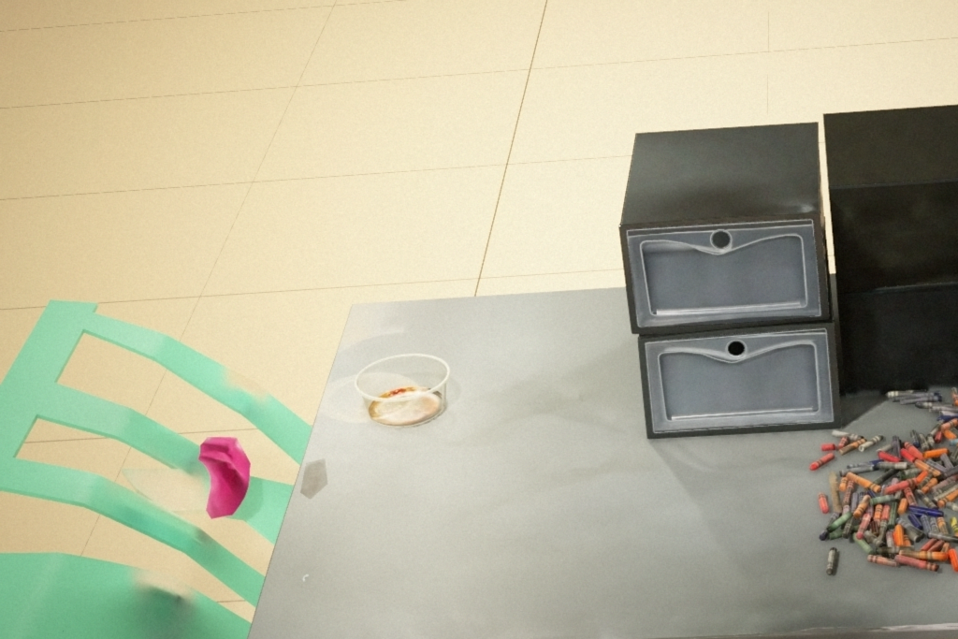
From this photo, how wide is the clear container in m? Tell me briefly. Roughly 0.11 m.
